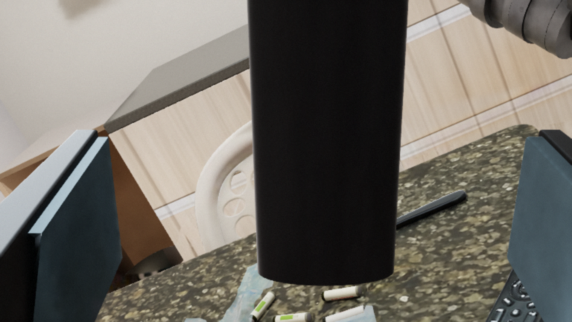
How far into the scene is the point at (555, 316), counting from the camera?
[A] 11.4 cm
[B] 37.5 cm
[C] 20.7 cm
[A]
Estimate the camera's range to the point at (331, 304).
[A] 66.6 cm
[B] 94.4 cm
[A]
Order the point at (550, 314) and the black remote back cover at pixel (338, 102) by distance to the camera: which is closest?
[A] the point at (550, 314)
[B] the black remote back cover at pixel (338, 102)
[A]
